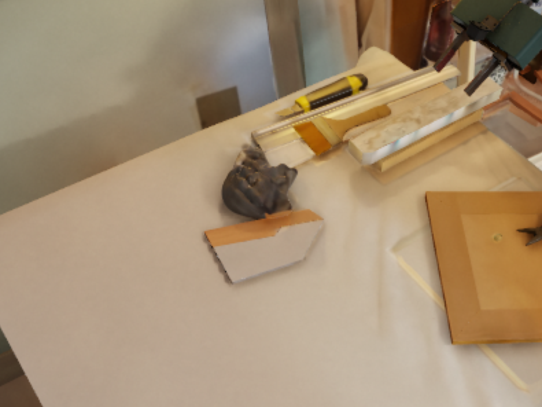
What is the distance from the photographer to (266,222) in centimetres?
102.2

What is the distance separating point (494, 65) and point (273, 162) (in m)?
0.380

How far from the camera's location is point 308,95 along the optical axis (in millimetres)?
1192

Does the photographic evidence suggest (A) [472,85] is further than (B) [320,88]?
No

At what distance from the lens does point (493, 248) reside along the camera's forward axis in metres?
0.977

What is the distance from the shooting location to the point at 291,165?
110.0 cm

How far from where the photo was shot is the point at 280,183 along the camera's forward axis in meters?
1.036

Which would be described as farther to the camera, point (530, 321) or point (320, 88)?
point (320, 88)

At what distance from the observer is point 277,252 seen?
0.983 m

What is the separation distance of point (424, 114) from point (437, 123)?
0.024 meters

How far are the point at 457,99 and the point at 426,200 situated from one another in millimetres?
206

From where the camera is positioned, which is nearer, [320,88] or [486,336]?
[486,336]

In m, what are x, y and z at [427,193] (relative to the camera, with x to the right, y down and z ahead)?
(0.242, -0.017, 1.050)

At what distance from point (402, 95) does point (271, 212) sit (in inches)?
14.34

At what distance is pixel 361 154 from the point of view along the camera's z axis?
1.061 metres

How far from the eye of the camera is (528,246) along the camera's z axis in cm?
97.7

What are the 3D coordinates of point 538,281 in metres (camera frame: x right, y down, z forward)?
(0.378, 0.109, 0.936)
